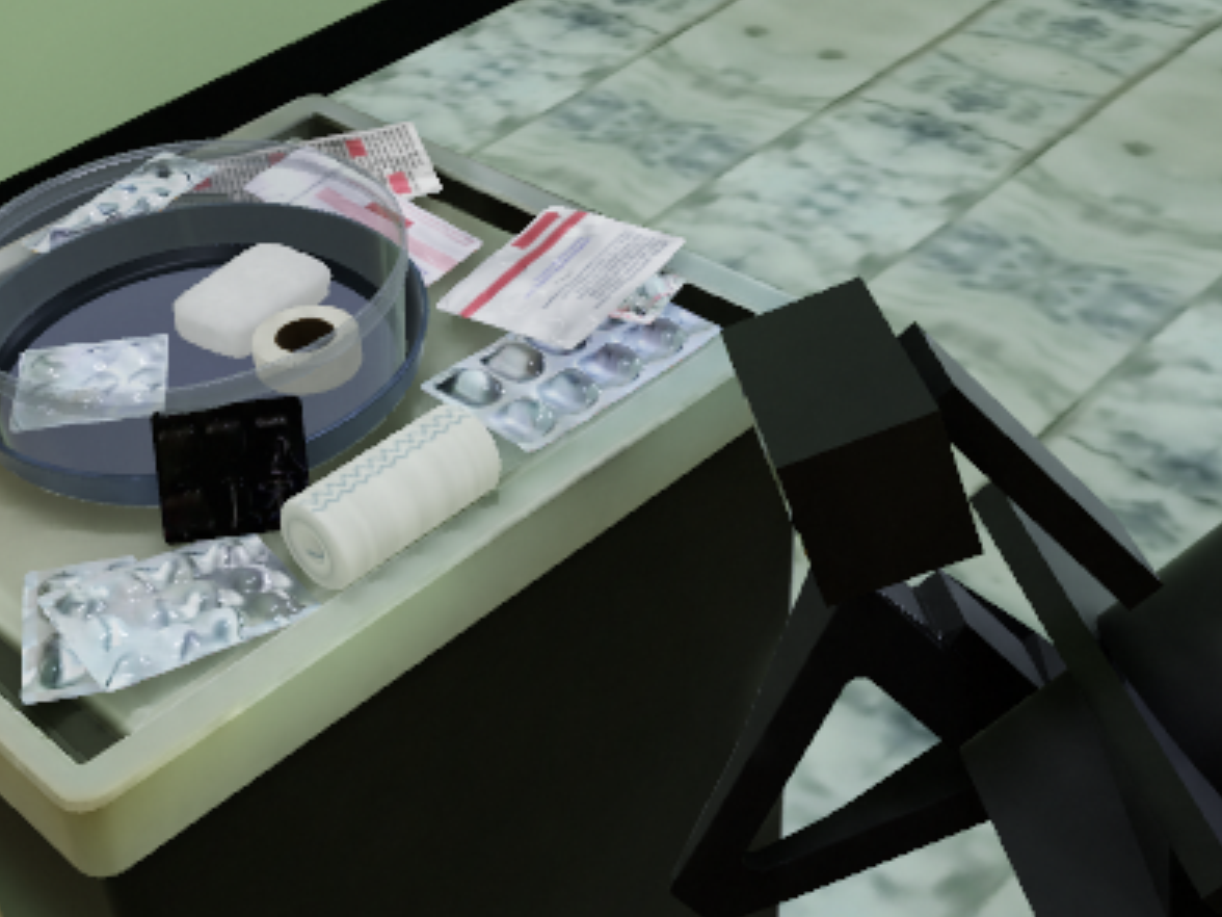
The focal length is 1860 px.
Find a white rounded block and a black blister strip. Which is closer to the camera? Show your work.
White rounded block: at (241, 282), depth ≈ 79.8 cm
Black blister strip: at (210, 469), depth ≈ 68.8 cm
Compare the depths: 68.8 < 79.8
Closer to the camera: black blister strip
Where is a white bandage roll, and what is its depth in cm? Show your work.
Position in the image: (431, 491)
Edge pixels: (293, 558), (489, 434)
Size in the image = sqrt((489 - 293)^2 + (558 - 434)^2) = 232 px
True size ≈ 8.5 cm
Distance from the camera = focal length * true size / size in the image = 1860 * 8.5 / 232 = 68.1 cm
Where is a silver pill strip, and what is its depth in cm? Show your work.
Position in the image: (151, 622)
Edge pixels: (68, 647), (286, 565)
Size in the image = sqrt((286 - 68)^2 + (647 - 565)^2) = 233 px
True size ≈ 8.6 cm
Distance from the camera = focal length * true size / size in the image = 1860 * 8.6 / 233 = 68.7 cm
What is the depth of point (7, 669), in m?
0.673
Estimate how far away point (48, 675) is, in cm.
64.8
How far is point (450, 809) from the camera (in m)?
0.745
